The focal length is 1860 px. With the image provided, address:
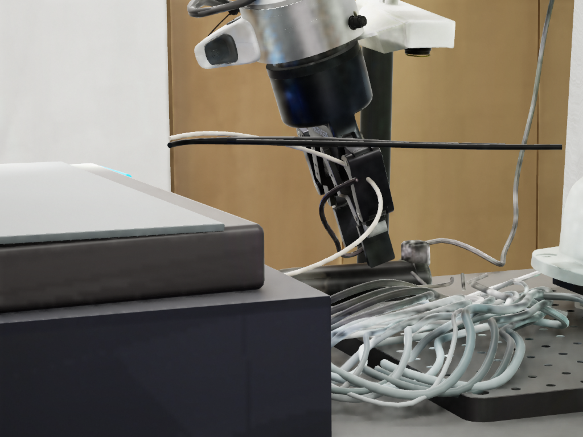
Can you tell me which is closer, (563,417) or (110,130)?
(563,417)

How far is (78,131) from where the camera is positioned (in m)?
2.50

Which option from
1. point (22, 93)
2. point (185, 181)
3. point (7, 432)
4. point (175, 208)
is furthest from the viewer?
point (185, 181)

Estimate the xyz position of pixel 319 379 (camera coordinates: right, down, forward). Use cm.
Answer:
(1.7, 9.8, 112.7)

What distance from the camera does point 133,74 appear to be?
8.307 feet

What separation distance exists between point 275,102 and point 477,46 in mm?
380

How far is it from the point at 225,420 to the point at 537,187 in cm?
203.1

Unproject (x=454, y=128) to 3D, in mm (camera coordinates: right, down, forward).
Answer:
(262, -145, 2982)

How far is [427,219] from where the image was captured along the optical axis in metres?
2.98

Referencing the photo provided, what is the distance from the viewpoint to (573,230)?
1389 mm

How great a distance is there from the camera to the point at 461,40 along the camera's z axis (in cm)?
296.5

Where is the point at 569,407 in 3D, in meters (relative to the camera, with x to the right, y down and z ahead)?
(0.180, 0.123, 1.202)

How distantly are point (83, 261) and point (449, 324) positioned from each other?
31.2 cm

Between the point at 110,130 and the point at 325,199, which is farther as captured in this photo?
the point at 110,130

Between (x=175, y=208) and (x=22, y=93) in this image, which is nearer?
(x=175, y=208)

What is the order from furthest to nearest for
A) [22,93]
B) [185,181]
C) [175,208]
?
[185,181] → [22,93] → [175,208]

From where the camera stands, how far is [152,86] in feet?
8.36

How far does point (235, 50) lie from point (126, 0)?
1.10 metres

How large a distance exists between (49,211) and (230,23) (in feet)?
1.15

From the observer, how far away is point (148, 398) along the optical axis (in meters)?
1.09

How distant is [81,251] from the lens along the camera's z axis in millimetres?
1086

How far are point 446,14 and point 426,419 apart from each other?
5.960ft

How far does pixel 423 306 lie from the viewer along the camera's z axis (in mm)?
1321
